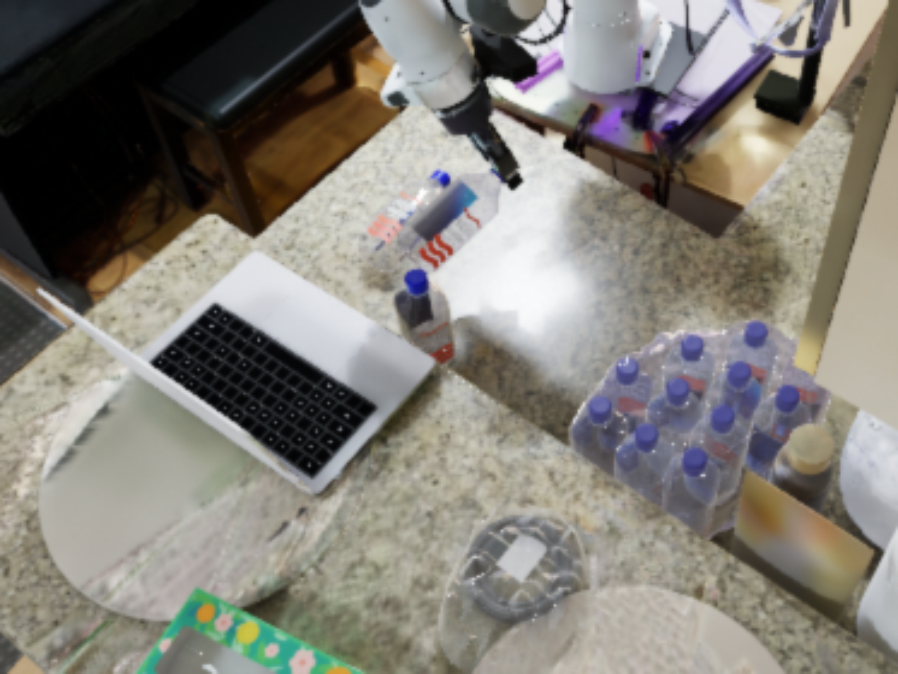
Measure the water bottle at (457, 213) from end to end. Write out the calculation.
True size ≈ 16.1 cm
Edge pixels: (409, 262), (495, 176)
Size in the image = √((495 - 409)² + (262 - 176)²) = 122 px
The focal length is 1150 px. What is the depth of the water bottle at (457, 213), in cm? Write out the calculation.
Depth = focal length × true size / size in the image = 1150 × 16.1 / 122 = 151.8 cm
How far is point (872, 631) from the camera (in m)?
1.276
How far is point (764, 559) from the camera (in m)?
1.312
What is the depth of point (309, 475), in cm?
132.5
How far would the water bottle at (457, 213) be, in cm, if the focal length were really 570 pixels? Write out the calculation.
Depth = focal length × true size / size in the image = 570 × 16.1 / 122 = 75.2 cm
